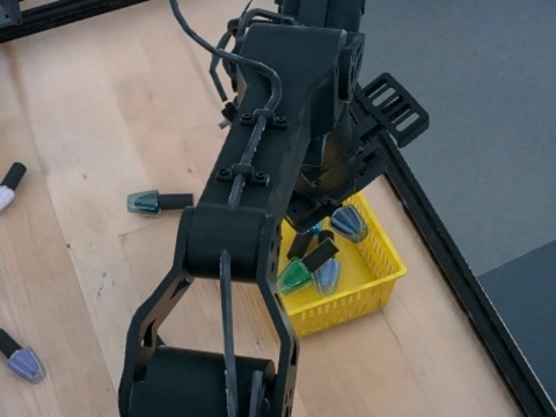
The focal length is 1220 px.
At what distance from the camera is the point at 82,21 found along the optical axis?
1324 mm

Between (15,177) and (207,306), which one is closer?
(207,306)

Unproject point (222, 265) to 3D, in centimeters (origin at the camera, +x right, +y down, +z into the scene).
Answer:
(-2.8, 2.9, 61.6)

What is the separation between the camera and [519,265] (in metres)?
1.748

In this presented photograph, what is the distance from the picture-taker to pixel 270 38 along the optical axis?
765 mm

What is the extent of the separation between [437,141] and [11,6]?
1.368 metres

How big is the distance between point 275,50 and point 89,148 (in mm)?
483

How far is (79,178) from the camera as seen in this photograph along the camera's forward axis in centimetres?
117.6

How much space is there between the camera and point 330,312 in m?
1.019

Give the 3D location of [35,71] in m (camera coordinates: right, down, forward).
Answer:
(-0.254, -0.144, 1.278)

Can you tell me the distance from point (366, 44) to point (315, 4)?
1688 millimetres

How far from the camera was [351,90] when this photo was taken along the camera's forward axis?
0.783 metres

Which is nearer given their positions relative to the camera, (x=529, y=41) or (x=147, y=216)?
(x=147, y=216)

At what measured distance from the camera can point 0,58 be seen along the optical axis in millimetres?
1294

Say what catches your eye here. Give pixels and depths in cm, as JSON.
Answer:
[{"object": "purple-blue nail polish", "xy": [33, 368], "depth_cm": 101.9}, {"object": "periwinkle blue nail polish", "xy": [322, 282], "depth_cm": 105.4}]

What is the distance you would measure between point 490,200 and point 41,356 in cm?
131.7

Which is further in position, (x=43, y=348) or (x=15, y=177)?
(x=15, y=177)

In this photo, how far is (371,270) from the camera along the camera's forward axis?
107.5 centimetres
